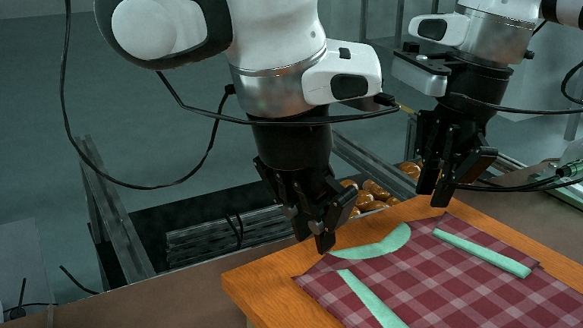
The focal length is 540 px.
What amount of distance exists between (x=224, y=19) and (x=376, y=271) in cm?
34.7

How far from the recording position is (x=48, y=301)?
1.170 m

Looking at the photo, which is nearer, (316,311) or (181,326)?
(316,311)

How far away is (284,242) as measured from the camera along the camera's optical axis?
0.848 m

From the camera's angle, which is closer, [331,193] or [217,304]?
[331,193]

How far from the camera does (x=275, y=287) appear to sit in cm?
60.4

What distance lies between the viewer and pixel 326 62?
0.456 metres

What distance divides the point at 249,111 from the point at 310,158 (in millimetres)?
73

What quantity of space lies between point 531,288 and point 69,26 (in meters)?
0.548

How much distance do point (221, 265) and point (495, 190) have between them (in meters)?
0.504

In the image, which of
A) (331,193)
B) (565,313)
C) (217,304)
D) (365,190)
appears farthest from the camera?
(365,190)

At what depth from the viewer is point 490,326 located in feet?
1.782

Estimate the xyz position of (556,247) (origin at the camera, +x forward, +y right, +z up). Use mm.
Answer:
(835, 409, -129)

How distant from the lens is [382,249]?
0.661 meters

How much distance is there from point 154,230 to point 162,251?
108 millimetres

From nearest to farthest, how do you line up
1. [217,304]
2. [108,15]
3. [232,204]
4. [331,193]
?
[108,15] < [331,193] < [217,304] < [232,204]

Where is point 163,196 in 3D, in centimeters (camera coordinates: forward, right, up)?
(250.0, -59.1, -14.9)

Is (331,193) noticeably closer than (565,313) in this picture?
Yes

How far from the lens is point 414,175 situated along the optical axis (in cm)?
190.1

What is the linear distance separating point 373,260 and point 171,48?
357 mm

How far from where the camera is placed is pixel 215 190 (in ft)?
8.371

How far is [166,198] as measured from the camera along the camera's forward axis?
248.2cm

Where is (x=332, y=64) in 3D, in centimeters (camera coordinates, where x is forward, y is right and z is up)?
(45.5, 3.5, 8.4)
